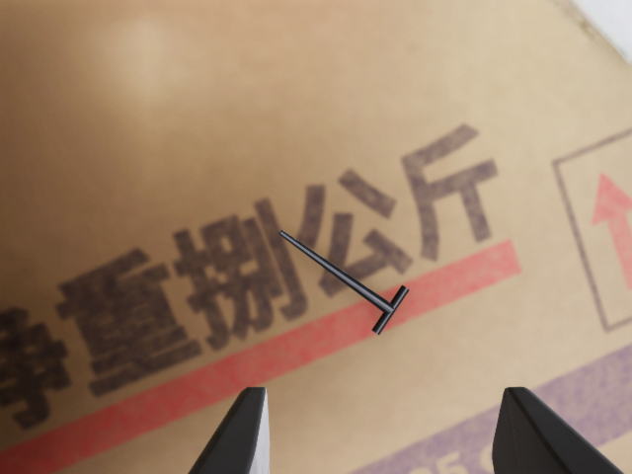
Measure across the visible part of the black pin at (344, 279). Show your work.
Actual span ≈ 6.4 cm
Endpoints: (289, 242), (393, 312)
Span in the image = √((393 - 289)² + (312 - 242)²) = 125 px
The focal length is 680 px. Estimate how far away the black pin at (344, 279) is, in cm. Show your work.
Depth = focal length × actual span / span in the image = 680 × 6.4 / 125 = 34.8 cm
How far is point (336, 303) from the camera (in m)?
0.346
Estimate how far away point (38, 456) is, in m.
0.326
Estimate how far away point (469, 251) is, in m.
0.356
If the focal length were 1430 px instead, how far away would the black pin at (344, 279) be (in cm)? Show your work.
Depth = focal length × actual span / span in the image = 1430 × 6.4 / 125 = 73.2 cm
